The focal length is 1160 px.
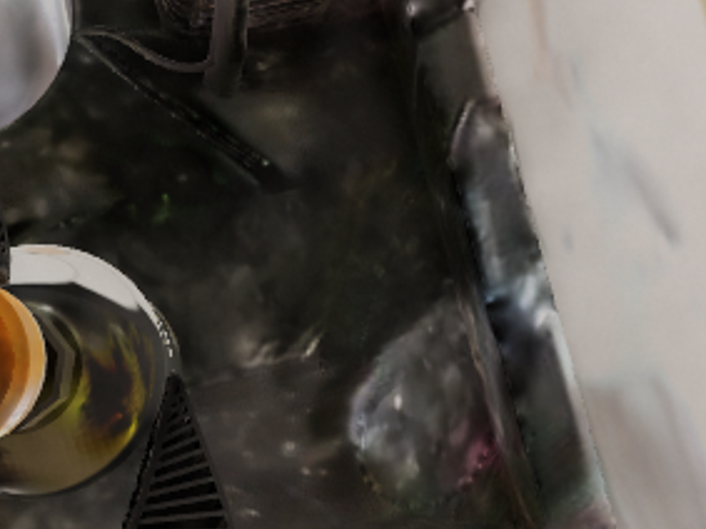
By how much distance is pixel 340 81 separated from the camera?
489 millimetres

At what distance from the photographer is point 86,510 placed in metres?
0.459

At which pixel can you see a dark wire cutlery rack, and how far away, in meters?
[198,26], 0.447 meters

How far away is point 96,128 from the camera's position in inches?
18.62

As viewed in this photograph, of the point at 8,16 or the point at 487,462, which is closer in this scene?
the point at 487,462

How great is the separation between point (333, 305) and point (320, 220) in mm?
35

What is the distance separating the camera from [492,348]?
45.1 cm

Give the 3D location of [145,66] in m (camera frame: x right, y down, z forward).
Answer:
(-0.086, -0.083, 0.478)

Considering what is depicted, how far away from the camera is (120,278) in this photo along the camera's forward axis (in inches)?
10.79

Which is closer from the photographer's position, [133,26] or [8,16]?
[133,26]

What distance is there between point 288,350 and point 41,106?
5.57 inches

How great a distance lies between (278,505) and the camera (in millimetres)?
470

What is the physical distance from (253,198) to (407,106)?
77 mm

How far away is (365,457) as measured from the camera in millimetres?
476

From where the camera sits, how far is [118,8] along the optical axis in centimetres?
47.9

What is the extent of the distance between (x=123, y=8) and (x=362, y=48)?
10.2cm

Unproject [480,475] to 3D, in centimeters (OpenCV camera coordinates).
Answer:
(5.2, 8.5, 48.2)
